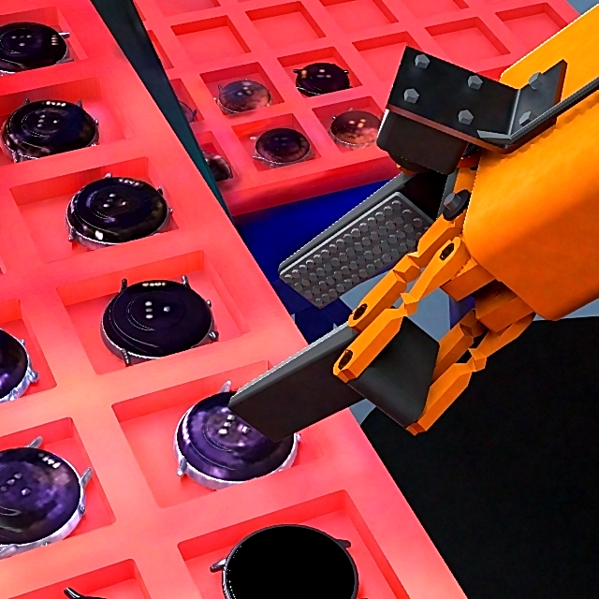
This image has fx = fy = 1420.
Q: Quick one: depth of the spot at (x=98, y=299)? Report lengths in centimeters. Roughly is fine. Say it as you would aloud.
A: fifty-seven centimetres
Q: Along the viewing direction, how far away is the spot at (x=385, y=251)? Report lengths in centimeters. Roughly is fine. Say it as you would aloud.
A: forty-eight centimetres
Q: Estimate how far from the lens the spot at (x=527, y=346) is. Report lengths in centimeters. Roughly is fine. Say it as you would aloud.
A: one hundred twelve centimetres
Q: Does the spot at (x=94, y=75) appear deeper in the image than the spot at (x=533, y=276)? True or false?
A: true
